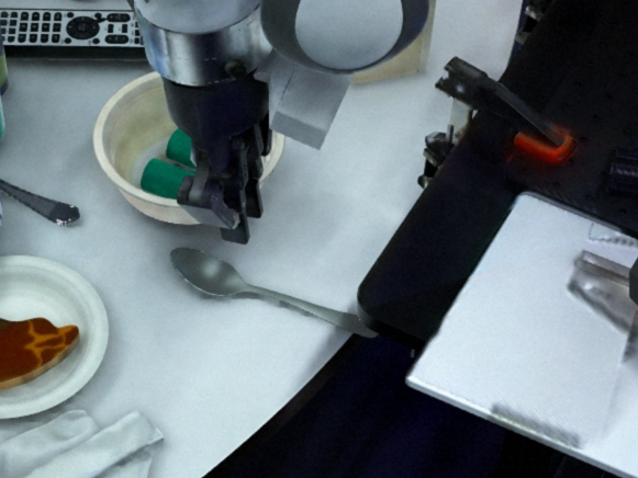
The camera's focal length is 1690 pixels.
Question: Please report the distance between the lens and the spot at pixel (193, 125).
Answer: 3.8ft.

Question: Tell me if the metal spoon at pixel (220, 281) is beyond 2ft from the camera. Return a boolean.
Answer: True

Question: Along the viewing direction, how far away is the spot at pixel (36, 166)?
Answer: 4.6ft.

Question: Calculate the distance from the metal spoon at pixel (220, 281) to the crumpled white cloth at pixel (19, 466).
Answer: 0.7ft.

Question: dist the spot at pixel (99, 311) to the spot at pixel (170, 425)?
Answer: 0.4ft.

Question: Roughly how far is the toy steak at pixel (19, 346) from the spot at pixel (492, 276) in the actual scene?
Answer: 1.2ft.

